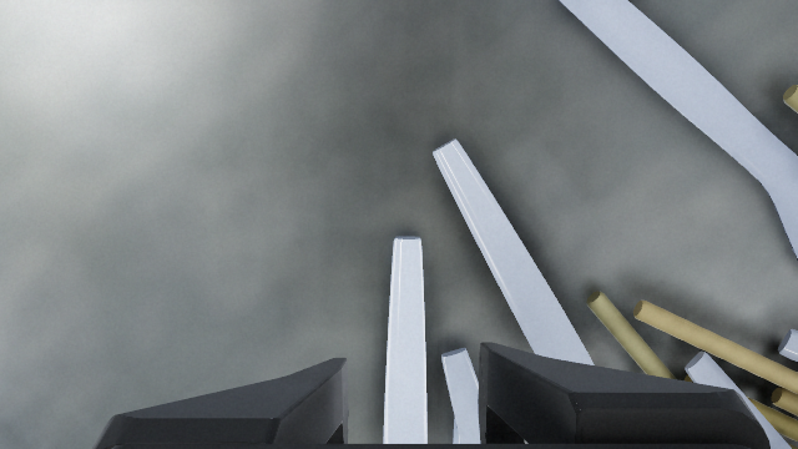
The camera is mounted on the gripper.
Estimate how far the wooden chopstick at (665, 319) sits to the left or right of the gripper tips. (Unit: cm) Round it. 6 cm to the right
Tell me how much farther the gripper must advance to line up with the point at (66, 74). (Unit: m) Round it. 0.05 m
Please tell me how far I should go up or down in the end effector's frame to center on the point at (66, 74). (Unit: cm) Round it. 5 cm up
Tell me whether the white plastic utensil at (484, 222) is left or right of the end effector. right
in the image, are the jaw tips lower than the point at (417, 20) yes
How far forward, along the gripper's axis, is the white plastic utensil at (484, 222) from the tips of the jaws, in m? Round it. 0.04 m
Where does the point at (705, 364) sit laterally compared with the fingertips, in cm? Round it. 7 cm to the right
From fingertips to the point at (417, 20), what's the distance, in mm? 78 mm
